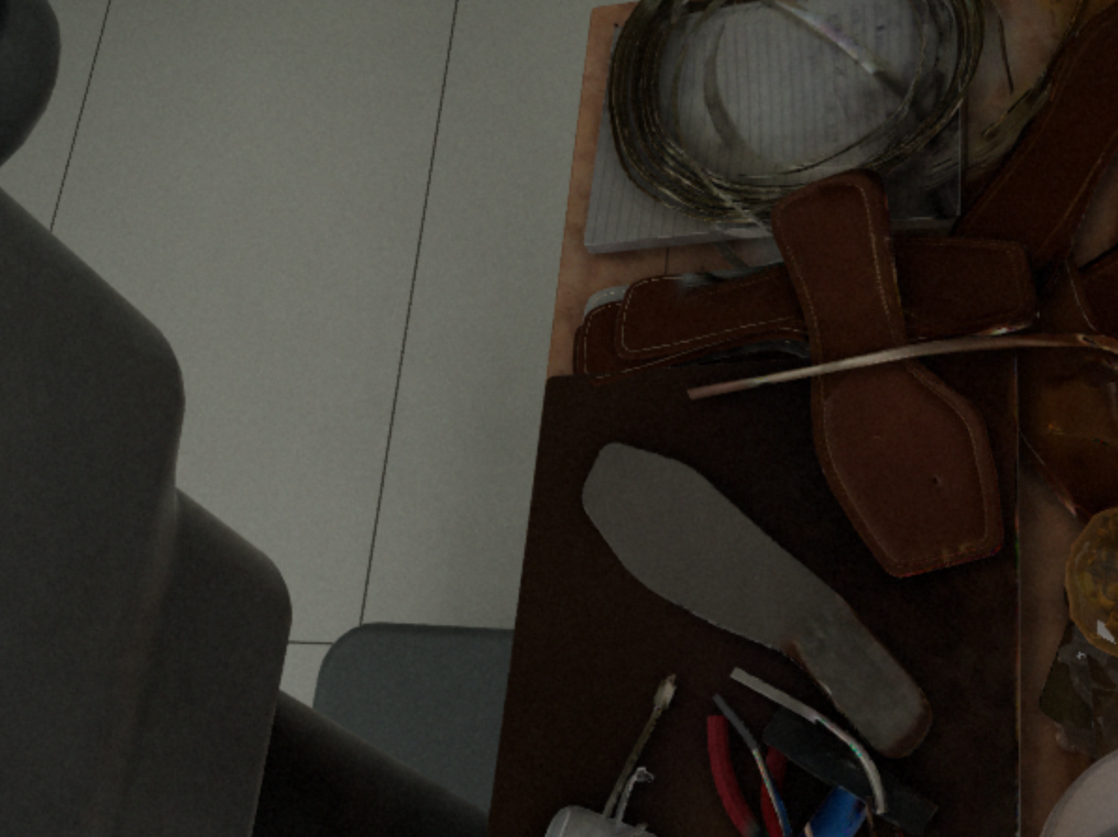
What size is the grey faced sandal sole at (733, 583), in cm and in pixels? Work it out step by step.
Real span ≈ 23.7 cm
Endpoints: (595, 462), (919, 745)
Apparent span = √((919 - 595)² + (745 - 462)²) = 430 px
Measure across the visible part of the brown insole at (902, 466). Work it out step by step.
Real span ≈ 8.8 cm
Endpoints: (828, 483), (990, 446)
Apparent span = √((990 - 828)² + (483 - 446)²) = 166 px
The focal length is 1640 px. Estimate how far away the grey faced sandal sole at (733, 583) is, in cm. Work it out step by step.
Distance = focal length · real span / apparent span = 1640 · 23.7 / 430 = 90.4 cm
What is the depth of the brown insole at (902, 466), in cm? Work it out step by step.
Distance = focal length · real span / apparent span = 1640 · 8.8 / 166 = 86.9 cm
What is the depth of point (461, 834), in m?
1.032
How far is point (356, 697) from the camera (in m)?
1.587
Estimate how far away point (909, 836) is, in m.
0.812
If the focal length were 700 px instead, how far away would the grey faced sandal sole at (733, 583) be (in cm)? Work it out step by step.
Distance = focal length · real span / apparent span = 700 · 23.7 / 430 = 38.6 cm
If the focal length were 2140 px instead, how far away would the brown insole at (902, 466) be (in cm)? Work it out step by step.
Distance = focal length · real span / apparent span = 2140 · 8.8 / 166 = 113.4 cm
